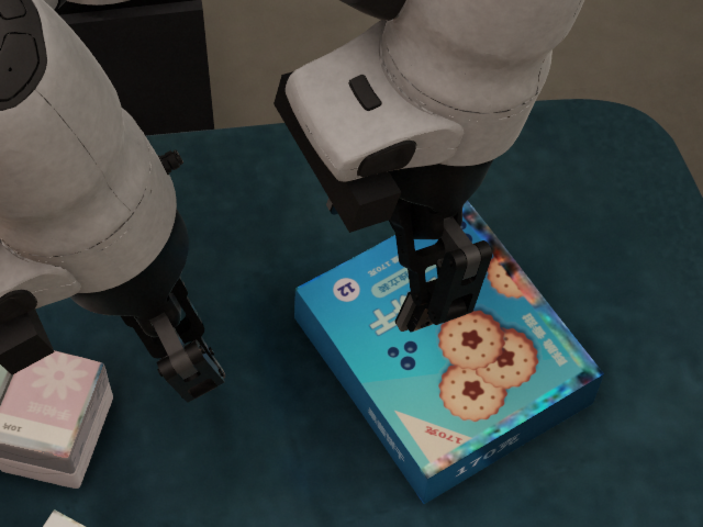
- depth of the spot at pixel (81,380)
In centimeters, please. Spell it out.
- one hundred three centimetres
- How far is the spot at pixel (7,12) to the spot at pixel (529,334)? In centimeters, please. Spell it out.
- forty-nine centimetres
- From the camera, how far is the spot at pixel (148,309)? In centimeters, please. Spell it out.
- eighty-six centimetres
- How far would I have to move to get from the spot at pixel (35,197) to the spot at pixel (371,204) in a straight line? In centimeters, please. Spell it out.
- nineteen centimetres
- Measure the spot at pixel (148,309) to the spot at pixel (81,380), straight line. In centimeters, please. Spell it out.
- nineteen centimetres
